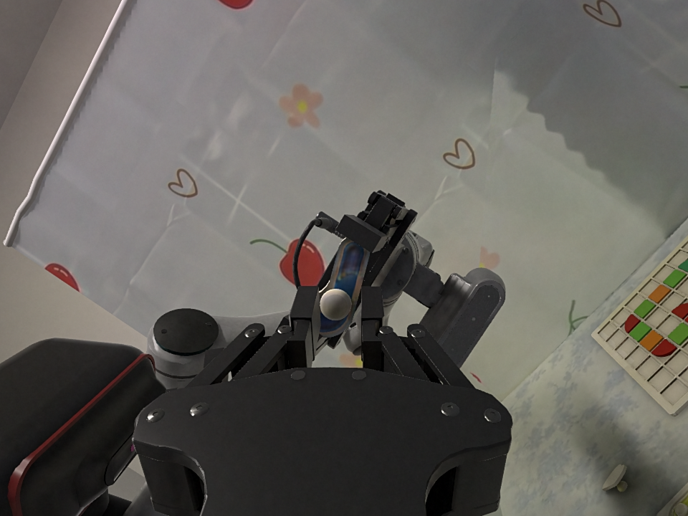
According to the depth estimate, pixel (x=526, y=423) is 74.1cm from the camera.
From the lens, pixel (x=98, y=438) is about 28.3cm away.
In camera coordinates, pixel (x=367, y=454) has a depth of 9.9cm.
